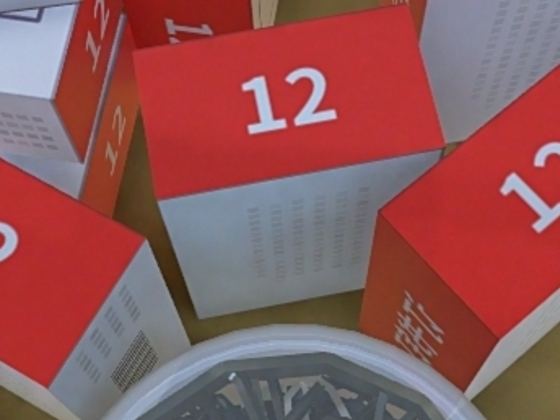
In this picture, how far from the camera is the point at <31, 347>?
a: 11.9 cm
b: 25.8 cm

a

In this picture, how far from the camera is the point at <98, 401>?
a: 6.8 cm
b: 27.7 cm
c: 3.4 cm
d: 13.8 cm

d

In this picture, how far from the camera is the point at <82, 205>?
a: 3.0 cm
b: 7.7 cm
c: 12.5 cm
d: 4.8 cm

c

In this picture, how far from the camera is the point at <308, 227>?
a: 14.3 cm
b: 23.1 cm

a

